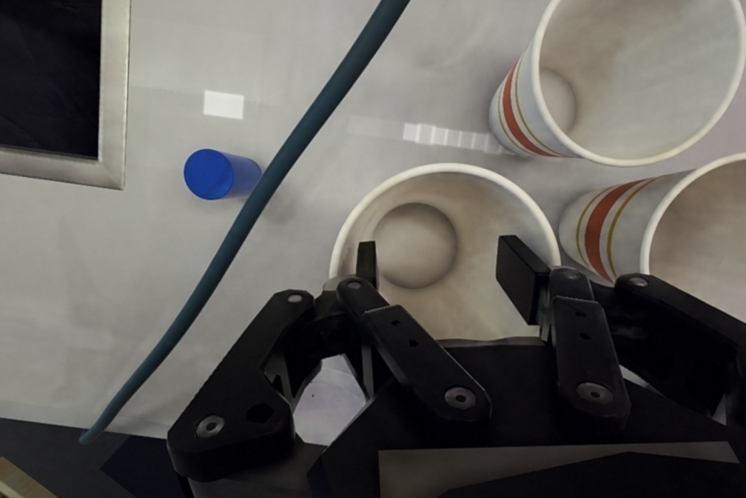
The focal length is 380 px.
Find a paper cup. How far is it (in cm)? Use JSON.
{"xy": [602, 96], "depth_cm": 24.1}
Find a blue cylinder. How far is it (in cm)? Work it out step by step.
Location: (229, 181)
Endpoints: (216, 200), (227, 152)
Size in pixels = √((227 − 216)² + (200 − 152)²) = 49 px
Actual size ≈ 3.0 cm
Distance from the camera = focal length × actual size / size in pixels = 380 × 3.0 / 49 = 23.3 cm
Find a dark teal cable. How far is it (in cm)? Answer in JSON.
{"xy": [380, 29], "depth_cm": 13.5}
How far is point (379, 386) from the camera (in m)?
0.10
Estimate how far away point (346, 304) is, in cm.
11.2
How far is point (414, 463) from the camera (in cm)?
6.4
